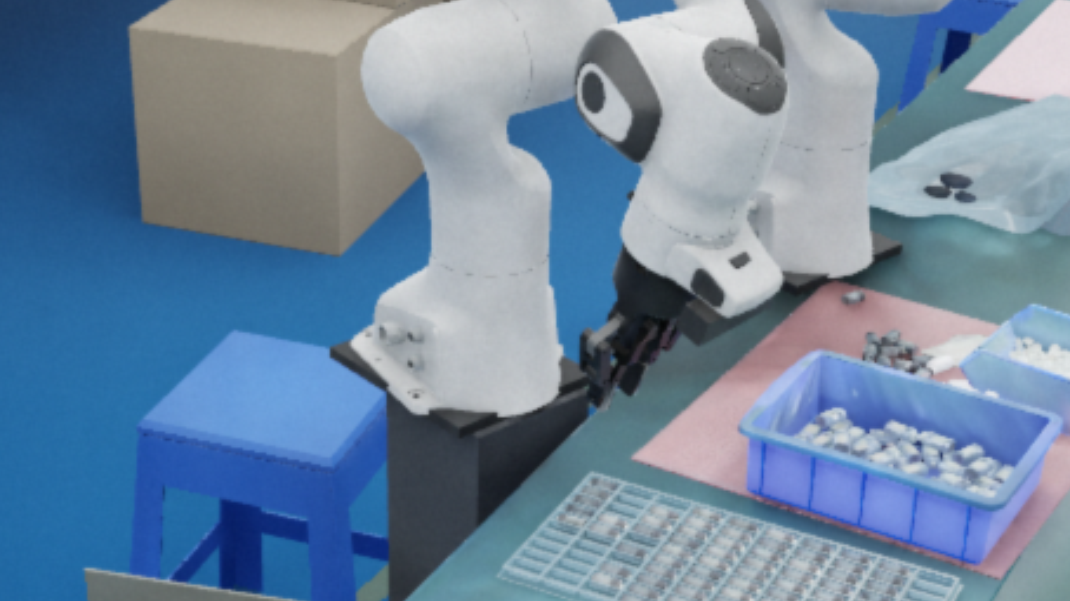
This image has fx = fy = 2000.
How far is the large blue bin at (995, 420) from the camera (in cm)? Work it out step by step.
True size ≈ 25.0 cm
Opposite edges: (752, 405), (1032, 494)
Apparent size = √((1032 - 752)² + (494 - 405)²) = 294 px
Distance = focal length · true size / apparent size = 2000 · 25.0 / 294 = 170.1 cm
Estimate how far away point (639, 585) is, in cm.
162.7
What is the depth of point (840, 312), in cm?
207.9
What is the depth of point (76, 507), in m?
3.13
